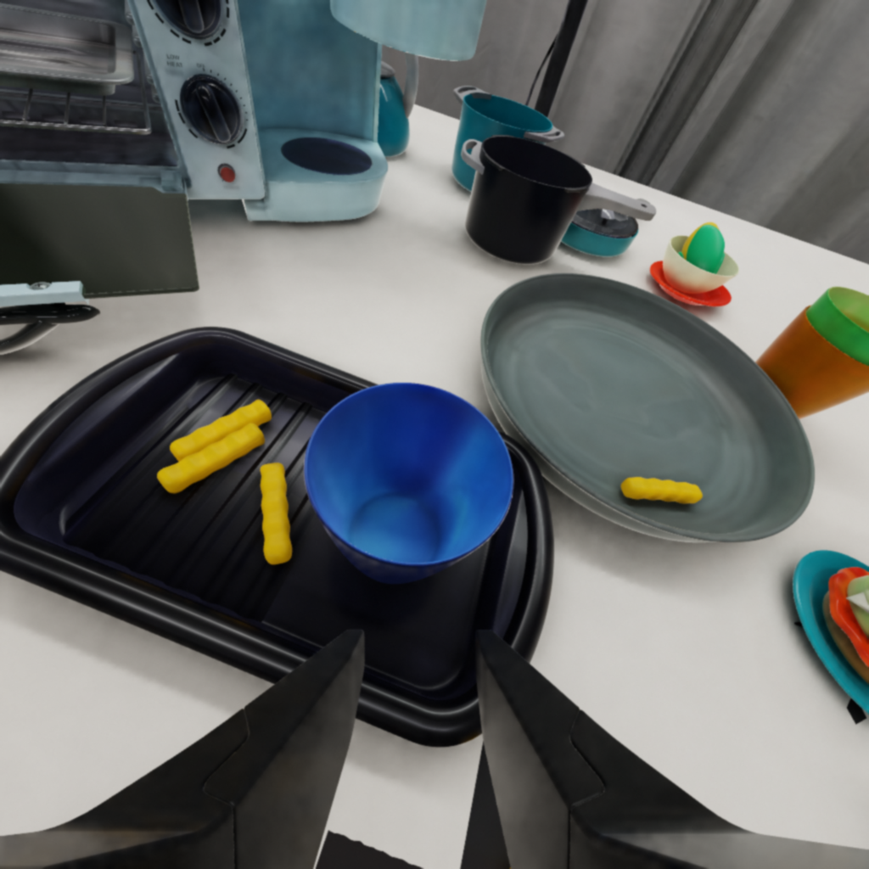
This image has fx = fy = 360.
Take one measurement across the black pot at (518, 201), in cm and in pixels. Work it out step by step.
Physical span ≈ 12.2 cm
Edges: (530, 264), (567, 154)
Apparent span = √((567 − 530)² + (264 − 154)²) = 116 px
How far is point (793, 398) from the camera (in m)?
0.29
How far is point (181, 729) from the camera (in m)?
0.14
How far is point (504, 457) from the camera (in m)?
0.15
